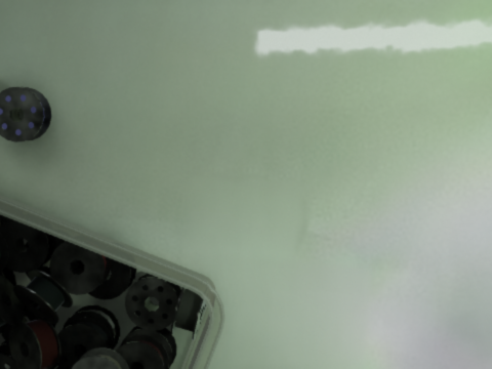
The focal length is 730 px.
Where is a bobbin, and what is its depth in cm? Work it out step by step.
Position in the image: (40, 117)
Edges: (21, 87), (21, 141)
Size in pixels = 141 − 87 = 54 px
Actual size ≈ 2.0 cm
Depth = focal length × actual size / size in pixels = 730 × 2.0 / 54 = 27.0 cm
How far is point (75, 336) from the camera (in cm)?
27.5
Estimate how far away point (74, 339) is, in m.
0.274
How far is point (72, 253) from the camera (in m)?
0.271
